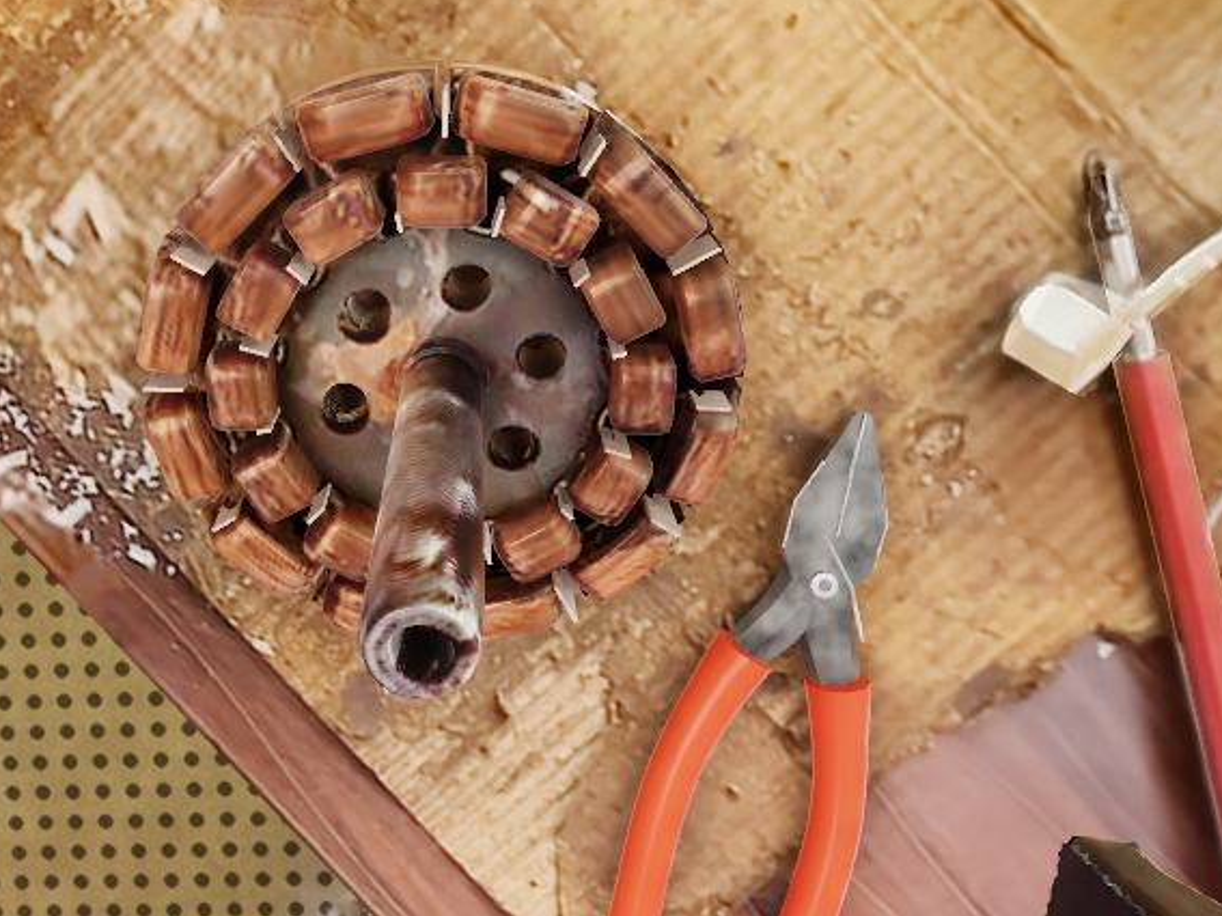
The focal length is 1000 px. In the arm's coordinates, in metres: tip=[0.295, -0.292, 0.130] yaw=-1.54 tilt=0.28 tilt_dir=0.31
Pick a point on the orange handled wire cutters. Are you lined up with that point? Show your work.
Orange handled wire cutters: pixel (845, 481)
Where the gripper would land: (530, 514)
Error right in the picture ≈ 0.076 m
Error up in the picture ≈ 0.003 m
Picture right, in the arm's axes = (cos(yaw), sin(yaw)) = (cos(-1.54), sin(-1.54)) = (0.031, -1.000)
Picture up, in the arm's axes = (-sin(yaw), cos(yaw)) = (1.000, 0.031)
Move = error right · picture right + error up · picture up = 0.076 · (0.031, -1.000) + 0.003 · (1.000, 0.031) = (0.005, -0.076) m
New position = tip + move = (0.295, -0.292) + (0.005, -0.076) = (0.300, -0.368) m
Distance to move = √(0.005² + (-0.076)²) = 0.076 m
Lined up (within 0.02 m)? 0.076 ≥ 0.02, so no
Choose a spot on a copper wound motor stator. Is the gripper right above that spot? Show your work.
Copper wound motor stator: pixel (335, 164)
Where the gripper would land: (530, 514)
Error right in the picture ≈ -0.038 m
Error up in the picture ≈ 0.074 m
Picture right, in the arm's axes = (cos(yaw), sin(yaw)) = (cos(-1.54), sin(-1.54)) = (0.031, -1.000)
Picture up, in the arm's axes = (-sin(yaw), cos(yaw)) = (1.000, 0.031)
Move = error right · picture right + error up · picture up = -0.038 · (0.031, -1.000) + 0.074 · (1.000, 0.031) = (0.073, 0.040) m
New position = tip + move = (0.295, -0.292) + (0.073, 0.040) = (0.368, -0.252) m
Distance to move = √(0.073² + 0.040²) = 0.083 m
Lined up (within 0.02 m)? 0.083 ≥ 0.02, so no
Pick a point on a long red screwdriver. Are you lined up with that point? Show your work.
Long red screwdriver: pixel (1160, 462)
Where the gripper would land: (530, 514)
Error right in the picture ≈ 0.149 m
Error up in the picture ≈ 0.008 m
Picture right, in the arm's axes = (cos(yaw), sin(yaw)) = (cos(-1.54), sin(-1.54)) = (0.031, -1.000)
Picture up, in the arm's axes = (-sin(yaw), cos(yaw)) = (1.000, 0.031)
Move = error right · picture right + error up · picture up = 0.149 · (0.031, -1.000) + 0.008 · (1.000, 0.031) = (0.013, -0.149) m
New position = tip + move = (0.295, -0.292) + (0.013, -0.149) = (0.308, -0.441) m
Distance to move = √(0.013² + (-0.149)²) = 0.150 m
Lined up (within 0.02 m)? 0.150 ≥ 0.02, so no
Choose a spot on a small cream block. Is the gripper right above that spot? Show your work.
Small cream block: pixel (1044, 320)
Where the gripper would land: (530, 514)
Error right in the picture ≈ 0.119 m
Error up in the picture ≈ 0.042 m
Picture right, in the arm's axes = (cos(yaw), sin(yaw)) = (cos(-1.54), sin(-1.54)) = (0.031, -1.000)
Picture up, in the arm's axes = (-sin(yaw), cos(yaw)) = (1.000, 0.031)
Move = error right · picture right + error up · picture up = 0.119 · (0.031, -1.000) + 0.042 · (1.000, 0.031) = (0.046, -0.118) m
New position = tip + move = (0.295, -0.292) + (0.046, -0.118) = (0.341, -0.410) m
Distance to move = √(0.046² + (-0.118)²) = 0.127 m
Lined up (within 0.02 m)? 0.127 ≥ 0.02, so no
